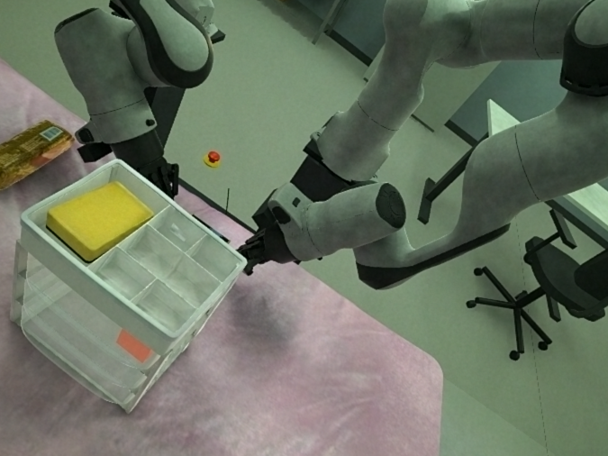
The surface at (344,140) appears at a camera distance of 865 millimeters.
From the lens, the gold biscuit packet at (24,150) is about 703 millimeters away.
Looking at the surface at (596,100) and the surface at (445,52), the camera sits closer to the surface at (596,100).
